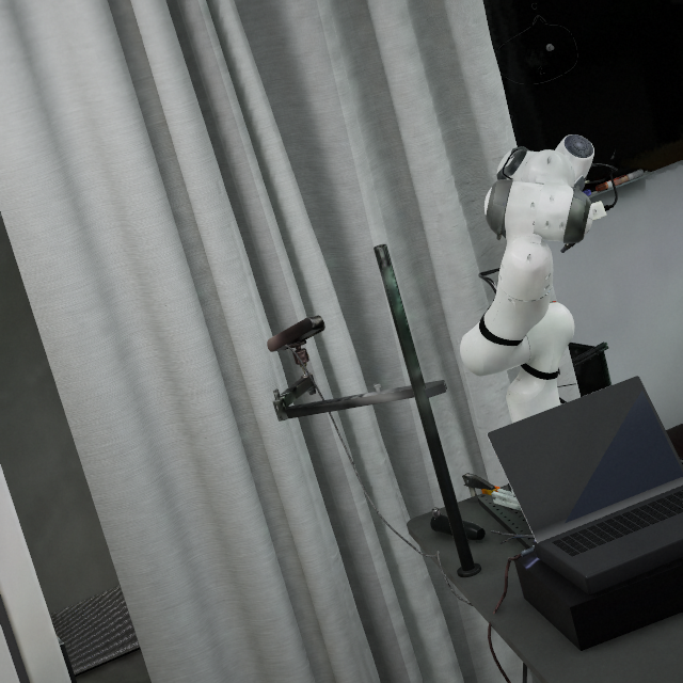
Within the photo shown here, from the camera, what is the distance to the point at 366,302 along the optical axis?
4866 millimetres

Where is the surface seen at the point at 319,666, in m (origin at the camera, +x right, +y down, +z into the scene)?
(-0.051, 0.760, 4.945)

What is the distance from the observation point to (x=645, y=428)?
418.1cm

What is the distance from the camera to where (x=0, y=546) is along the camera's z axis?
3.338m

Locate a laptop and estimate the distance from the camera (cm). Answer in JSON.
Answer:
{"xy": [569, 491], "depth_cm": 411.5}

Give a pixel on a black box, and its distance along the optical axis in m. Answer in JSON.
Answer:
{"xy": [618, 608], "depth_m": 3.895}

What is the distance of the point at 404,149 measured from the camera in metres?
4.866

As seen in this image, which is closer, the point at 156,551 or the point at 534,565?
the point at 534,565

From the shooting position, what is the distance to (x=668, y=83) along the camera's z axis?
6429 mm

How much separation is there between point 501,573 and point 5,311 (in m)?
2.304

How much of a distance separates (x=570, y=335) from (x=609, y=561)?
0.697m

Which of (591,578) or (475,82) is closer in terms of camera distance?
(591,578)

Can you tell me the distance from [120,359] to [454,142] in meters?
0.970

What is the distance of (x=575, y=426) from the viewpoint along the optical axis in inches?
163.99

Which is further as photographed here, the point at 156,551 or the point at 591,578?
the point at 156,551

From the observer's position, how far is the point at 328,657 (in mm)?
4924

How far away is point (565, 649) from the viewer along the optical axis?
3920 millimetres

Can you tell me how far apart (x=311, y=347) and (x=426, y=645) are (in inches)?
30.82

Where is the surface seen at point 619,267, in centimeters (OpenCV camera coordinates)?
(85.5, -22.8, 650.6)
